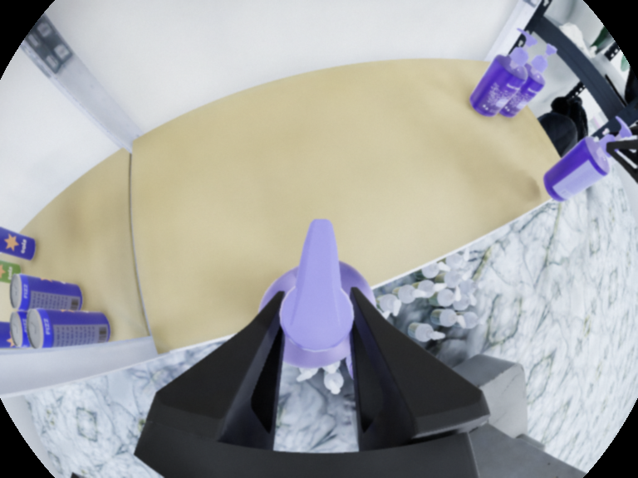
(1) the depth at the purple pump bottle at (503, 75)?
(A) 6.1 inches (B) 3.5 inches (C) 10.5 inches
Solution: C
(2) What distance is point (306, 169) from the camera at?
(A) 4.2 inches (B) 7.5 inches (C) 2.3 inches (D) 13.3 inches
Solution: D
(3) In terms of depth, which comes first from the camera: point (234, 307) or point (262, 122)?
(A) point (234, 307) (B) point (262, 122)
Solution: A
(4) What distance is point (365, 178) from the camera at?
(A) 28.1 inches (B) 13.3 inches
Solution: B
(5) How far off is point (238, 314) from whoever took this picture?
(A) 11.5 inches (B) 24.7 inches (C) 52.8 inches
Solution: A
